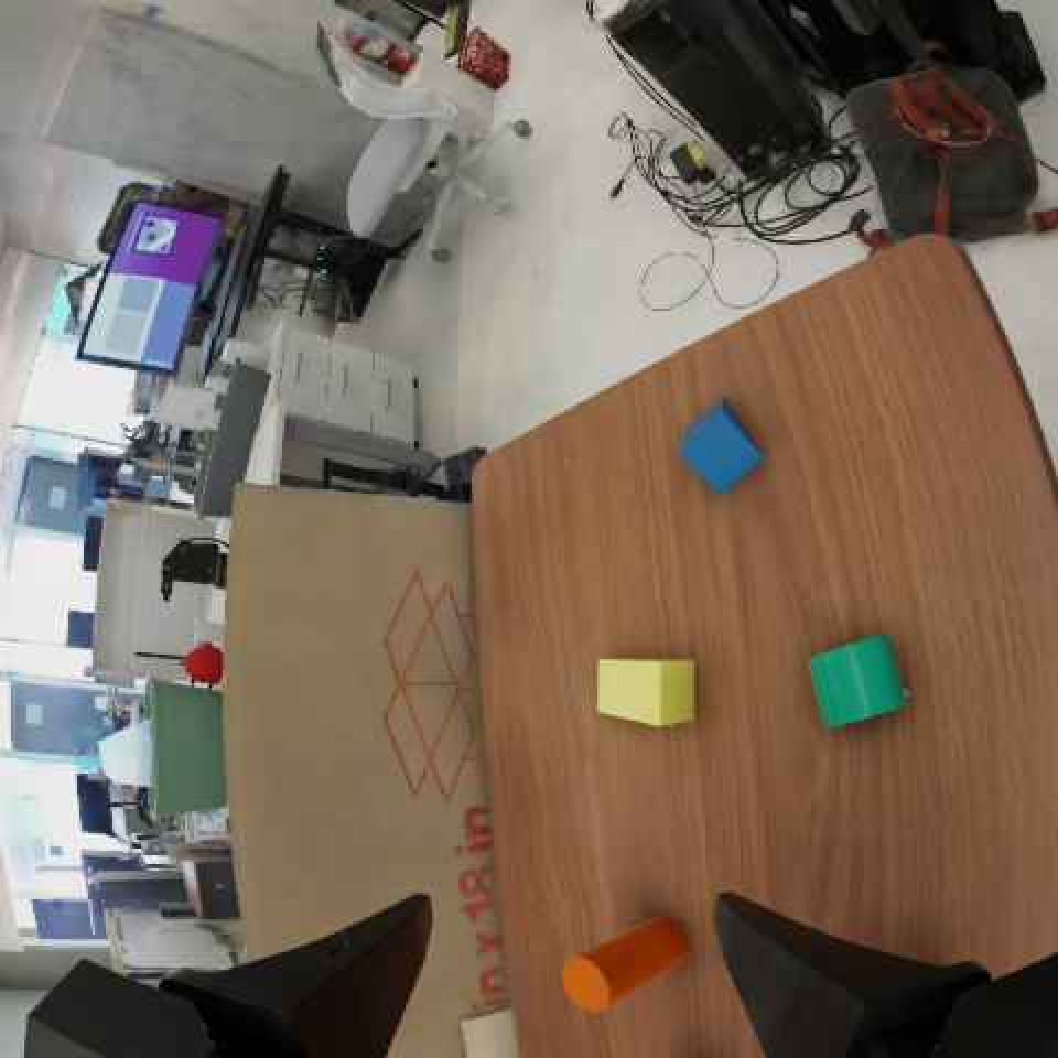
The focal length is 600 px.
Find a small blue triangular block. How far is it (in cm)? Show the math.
Position in the image: (715, 461)
Edge pixels: (694, 471), (744, 427)
Apparent size = √((744 - 694)² + (471 - 427)²) = 67 px
Physical size ≈ 3.1 cm
Depth = focal length · physical size / apparent size = 600 · 3.1 / 67 = 27.8 cm
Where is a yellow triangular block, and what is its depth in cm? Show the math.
Position in the image: (627, 684)
Edge pixels: (645, 659), (645, 722)
Apparent size = 722 - 659 = 63 px
Physical size ≈ 2.9 cm
Depth = focal length · physical size / apparent size = 600 · 2.9 / 63 = 27.6 cm
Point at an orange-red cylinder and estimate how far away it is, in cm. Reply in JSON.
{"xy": [620, 962], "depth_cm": 21.5}
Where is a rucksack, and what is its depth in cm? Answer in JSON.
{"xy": [968, 177], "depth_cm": 71.5}
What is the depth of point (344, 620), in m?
0.369
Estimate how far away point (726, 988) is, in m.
0.223
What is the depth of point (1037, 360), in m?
0.724
